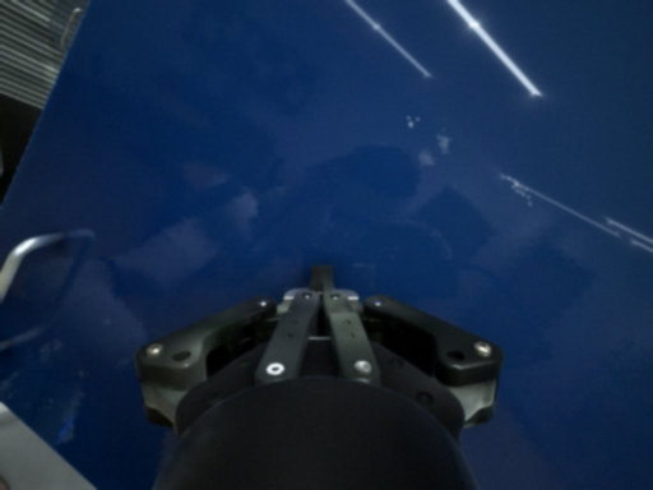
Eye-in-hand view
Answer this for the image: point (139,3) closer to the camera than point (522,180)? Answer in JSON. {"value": false}
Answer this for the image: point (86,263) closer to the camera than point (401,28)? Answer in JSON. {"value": false}
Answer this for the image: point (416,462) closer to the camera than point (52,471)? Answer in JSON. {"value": true}
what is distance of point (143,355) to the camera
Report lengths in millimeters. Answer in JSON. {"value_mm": 127}
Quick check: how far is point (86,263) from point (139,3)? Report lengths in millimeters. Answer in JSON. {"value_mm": 164}
